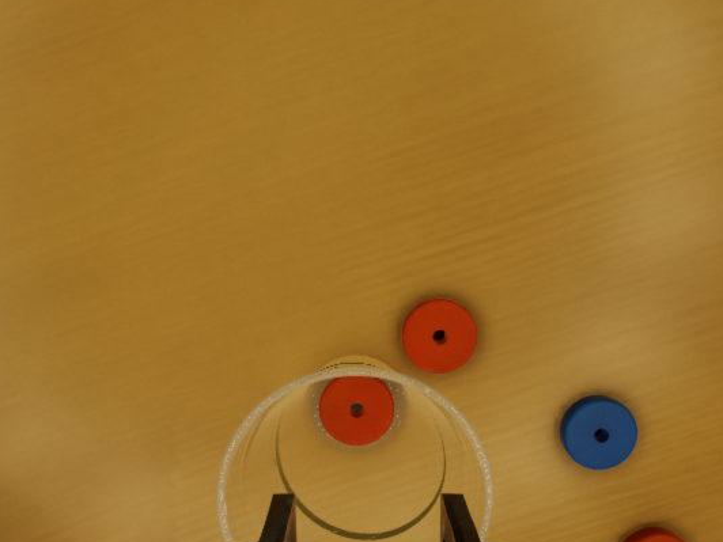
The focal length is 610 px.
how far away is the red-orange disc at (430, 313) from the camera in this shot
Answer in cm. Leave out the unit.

30.3

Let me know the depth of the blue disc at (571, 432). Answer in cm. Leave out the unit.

31.0

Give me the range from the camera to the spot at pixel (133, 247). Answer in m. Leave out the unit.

0.307

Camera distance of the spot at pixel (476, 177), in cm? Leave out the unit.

30.6

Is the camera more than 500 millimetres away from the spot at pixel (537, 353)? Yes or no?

no

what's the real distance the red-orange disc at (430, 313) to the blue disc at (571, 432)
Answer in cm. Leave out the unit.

9.6

